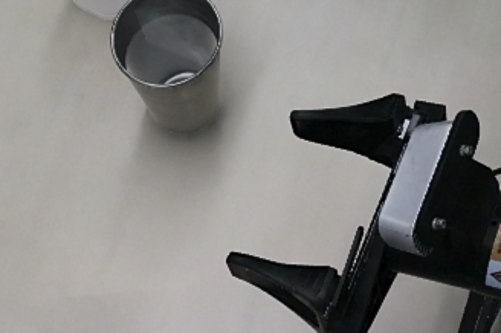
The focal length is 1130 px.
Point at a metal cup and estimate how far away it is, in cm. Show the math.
Position in the image: (177, 25)
Endpoints: (113, 59), (219, 59)
Size in the image = 219 - 113 = 106 px
Real size ≈ 8.2 cm
Depth = focal length × real size / size in the image = 1130 × 8.2 / 106 = 87.4 cm
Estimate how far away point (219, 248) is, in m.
0.951
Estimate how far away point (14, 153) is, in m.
1.007
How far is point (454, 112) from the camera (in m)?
0.946
